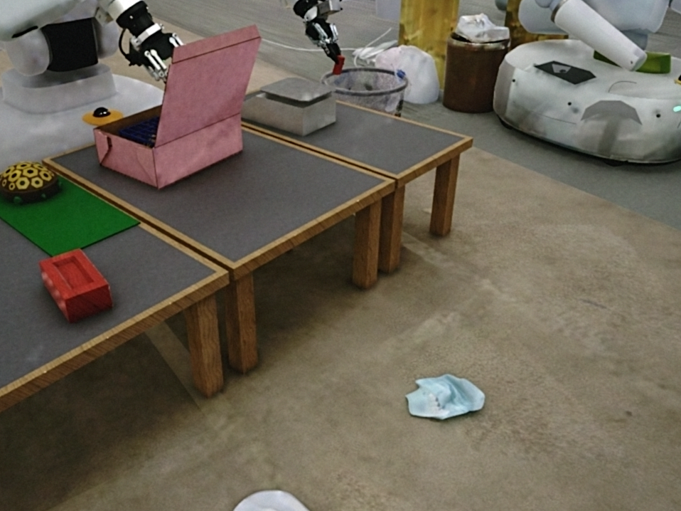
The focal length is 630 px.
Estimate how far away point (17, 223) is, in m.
1.097
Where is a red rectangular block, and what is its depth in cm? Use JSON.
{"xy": [87, 284], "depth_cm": 86.1}
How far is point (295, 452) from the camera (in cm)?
95.5
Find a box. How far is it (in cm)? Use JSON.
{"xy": [201, 102], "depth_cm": 117.7}
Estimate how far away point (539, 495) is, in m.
0.881
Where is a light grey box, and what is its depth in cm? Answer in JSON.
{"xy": [288, 101], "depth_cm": 142.9}
